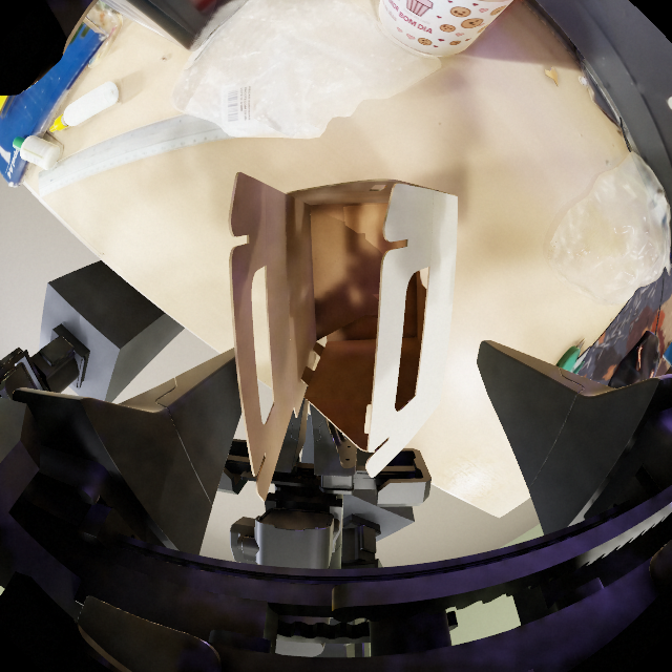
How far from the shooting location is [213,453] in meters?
0.079

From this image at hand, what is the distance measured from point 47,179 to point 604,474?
45.7cm

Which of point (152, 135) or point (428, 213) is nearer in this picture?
point (428, 213)

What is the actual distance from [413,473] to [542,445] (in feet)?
0.555

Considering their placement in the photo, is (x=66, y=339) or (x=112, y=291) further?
(x=112, y=291)

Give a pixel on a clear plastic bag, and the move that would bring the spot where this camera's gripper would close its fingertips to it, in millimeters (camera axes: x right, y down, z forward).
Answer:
(634,211), offset (252, -118, 52)

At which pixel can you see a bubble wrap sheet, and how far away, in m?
(275, 95), 0.178 m

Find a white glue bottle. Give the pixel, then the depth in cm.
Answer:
(95,105), 15.9 cm

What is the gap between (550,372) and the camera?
0.072 m

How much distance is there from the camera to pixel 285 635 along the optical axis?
0.117 feet

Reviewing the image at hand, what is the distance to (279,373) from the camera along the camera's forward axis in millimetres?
135

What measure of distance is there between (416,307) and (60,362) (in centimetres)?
38.8

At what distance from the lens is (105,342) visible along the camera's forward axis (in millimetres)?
289

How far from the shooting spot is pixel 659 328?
0.837ft

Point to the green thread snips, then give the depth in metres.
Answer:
[576, 361], 0.271 metres

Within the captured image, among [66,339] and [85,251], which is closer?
[66,339]

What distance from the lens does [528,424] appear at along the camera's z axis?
0.077 metres

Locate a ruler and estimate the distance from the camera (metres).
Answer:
(86, 165), 0.199 metres

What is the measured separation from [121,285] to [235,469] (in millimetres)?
317

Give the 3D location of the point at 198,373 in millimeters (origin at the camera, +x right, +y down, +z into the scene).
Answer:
(-38, 10, 80)

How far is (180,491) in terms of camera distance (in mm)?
61

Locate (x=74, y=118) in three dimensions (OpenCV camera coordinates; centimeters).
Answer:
(-24.9, -20.7, 16.1)
